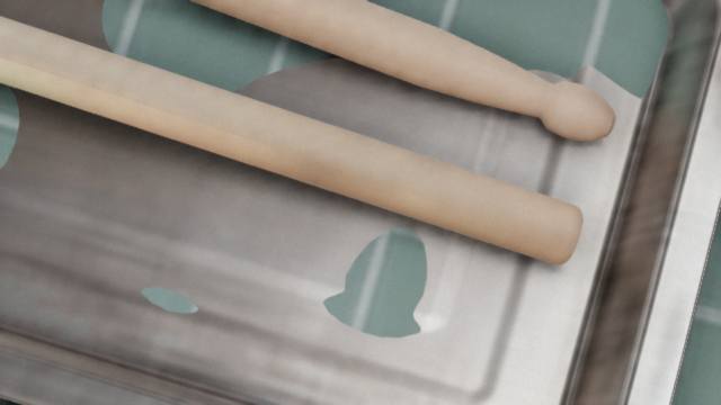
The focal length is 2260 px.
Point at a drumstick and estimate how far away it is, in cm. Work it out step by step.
Location: (328, 30)
Opposite edges: (396, 77), (418, 20)
Size in pixels = √((418 - 396)² + (77 - 20)²) = 61 px
Actual size ≈ 1.5 cm
Distance from the camera = focal length × actual size / size in pixels = 2260 × 1.5 / 61 = 55.6 cm
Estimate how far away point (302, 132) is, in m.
0.552
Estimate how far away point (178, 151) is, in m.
0.571
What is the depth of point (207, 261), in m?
0.561
